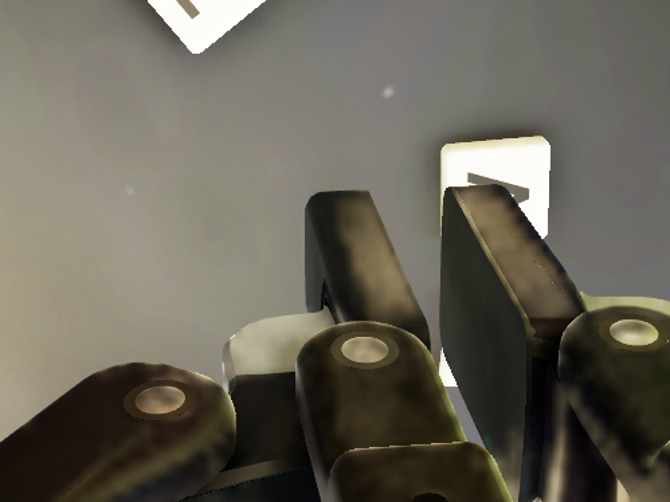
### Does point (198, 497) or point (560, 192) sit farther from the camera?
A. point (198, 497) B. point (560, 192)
B.

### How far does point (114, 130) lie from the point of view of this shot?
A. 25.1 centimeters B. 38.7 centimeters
A.

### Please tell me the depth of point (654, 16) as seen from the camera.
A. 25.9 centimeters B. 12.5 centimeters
A.

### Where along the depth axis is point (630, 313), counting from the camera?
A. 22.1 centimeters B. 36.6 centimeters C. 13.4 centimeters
C.

